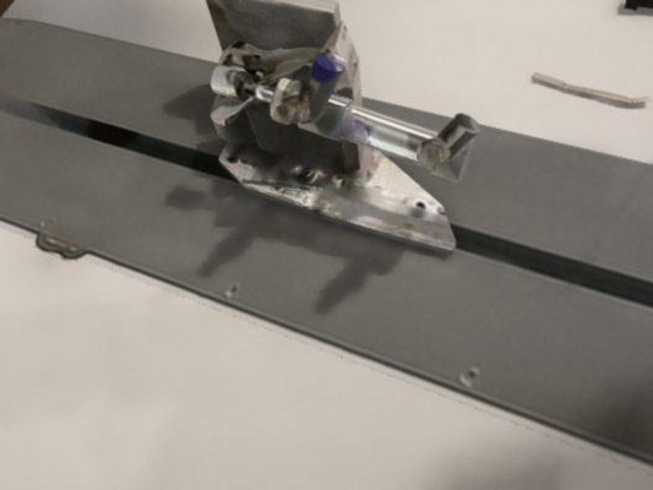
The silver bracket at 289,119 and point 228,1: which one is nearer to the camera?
the silver bracket at 289,119

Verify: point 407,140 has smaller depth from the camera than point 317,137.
yes

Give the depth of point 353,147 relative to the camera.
294mm

